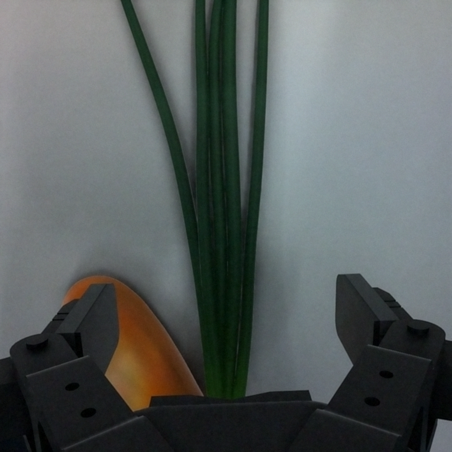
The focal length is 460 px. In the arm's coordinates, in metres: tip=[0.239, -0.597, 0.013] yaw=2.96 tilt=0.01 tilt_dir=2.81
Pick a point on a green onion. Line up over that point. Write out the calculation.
Green onion: at (216, 320)
Going straight down, the gripper lands at: (222, 242)
Gap right in the image ~ -0.005 m
Gap up in the image ~ -0.040 m
Image right, in the arm's axes = (cos(yaw), sin(yaw)) = (cos(2.96), sin(2.96)) = (-0.984, 0.181)
Image up, in the arm's axes = (-sin(yaw), cos(yaw)) = (-0.181, -0.984)
Move = gap right * image right + gap up * image up = -0.005 * (-0.984, 0.181) + (-0.040) * (-0.181, -0.984) = (0.012, 0.038) m
Target = tip + move = (0.239, -0.597) + (0.012, 0.038) = (0.251, -0.559) m
Length of the move = sqrt(0.012**2 + 0.038**2) = 0.040 m
Lined up already (within 0.02 m)? 0.040 >= 0.02, so no
